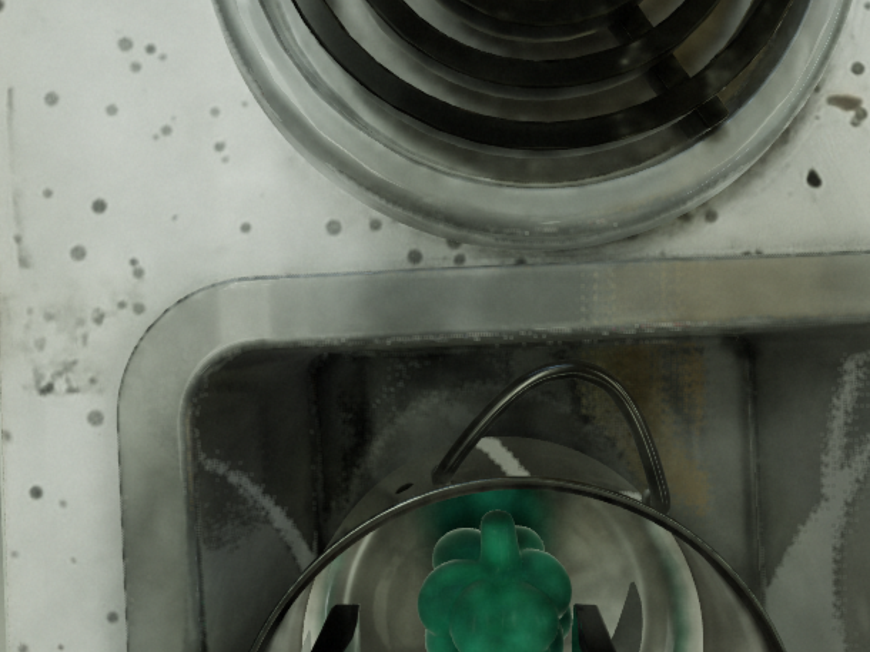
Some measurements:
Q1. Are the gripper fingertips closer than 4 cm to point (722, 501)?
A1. no

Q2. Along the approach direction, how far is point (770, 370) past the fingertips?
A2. 0.02 m

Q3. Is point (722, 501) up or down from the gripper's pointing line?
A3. up

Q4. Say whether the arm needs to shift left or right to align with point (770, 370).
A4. right

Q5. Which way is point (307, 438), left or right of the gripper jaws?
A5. left

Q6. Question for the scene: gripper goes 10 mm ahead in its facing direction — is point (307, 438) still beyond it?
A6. yes

